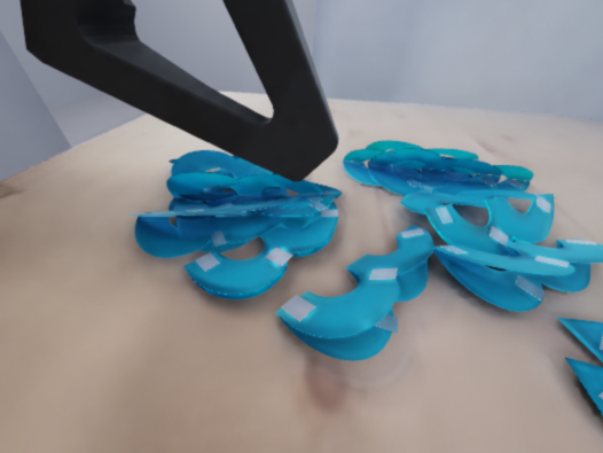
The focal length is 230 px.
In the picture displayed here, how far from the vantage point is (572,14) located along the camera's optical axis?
317 millimetres

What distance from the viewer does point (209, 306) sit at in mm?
92

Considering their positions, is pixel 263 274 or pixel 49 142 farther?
pixel 49 142

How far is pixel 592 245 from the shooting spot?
0.13m

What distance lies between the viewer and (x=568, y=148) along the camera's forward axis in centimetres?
26.7

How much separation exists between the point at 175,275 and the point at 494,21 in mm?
485

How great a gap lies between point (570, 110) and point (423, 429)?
1.769 ft

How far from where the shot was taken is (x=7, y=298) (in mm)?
84

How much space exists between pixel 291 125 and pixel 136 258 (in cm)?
10.6

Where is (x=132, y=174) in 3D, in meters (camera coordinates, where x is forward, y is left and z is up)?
(0.161, 0.131, 0.040)

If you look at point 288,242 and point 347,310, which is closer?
point 347,310

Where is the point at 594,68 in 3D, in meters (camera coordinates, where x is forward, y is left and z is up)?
(0.350, -0.398, 0.218)

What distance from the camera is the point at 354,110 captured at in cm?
33.0

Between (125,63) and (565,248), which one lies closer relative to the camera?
(125,63)

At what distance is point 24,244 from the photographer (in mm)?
104

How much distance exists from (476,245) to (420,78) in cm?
35.9

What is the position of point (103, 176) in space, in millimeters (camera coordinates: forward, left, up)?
(157, 151, 38)

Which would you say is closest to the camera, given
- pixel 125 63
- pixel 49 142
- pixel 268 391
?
pixel 125 63

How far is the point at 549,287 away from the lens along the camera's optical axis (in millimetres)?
116

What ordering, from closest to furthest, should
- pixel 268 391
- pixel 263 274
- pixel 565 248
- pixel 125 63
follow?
pixel 125 63
pixel 268 391
pixel 263 274
pixel 565 248

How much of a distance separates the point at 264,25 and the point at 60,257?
0.457 feet

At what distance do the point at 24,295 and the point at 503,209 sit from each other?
0.793 ft

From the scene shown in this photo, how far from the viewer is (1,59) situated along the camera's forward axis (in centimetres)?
59.7
